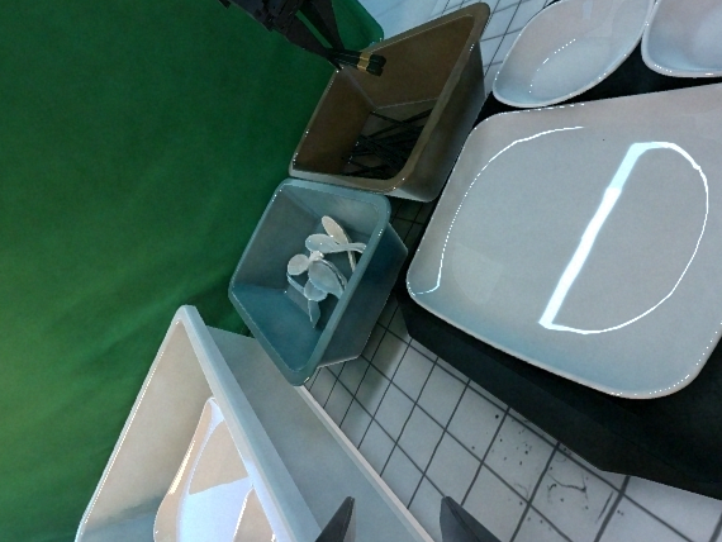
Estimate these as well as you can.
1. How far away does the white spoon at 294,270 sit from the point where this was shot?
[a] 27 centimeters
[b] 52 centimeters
[b] 52 centimeters
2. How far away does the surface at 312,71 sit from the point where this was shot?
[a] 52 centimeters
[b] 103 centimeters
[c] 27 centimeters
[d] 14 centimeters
[a] 52 centimeters
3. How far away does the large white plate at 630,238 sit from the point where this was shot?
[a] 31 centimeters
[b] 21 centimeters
[b] 21 centimeters
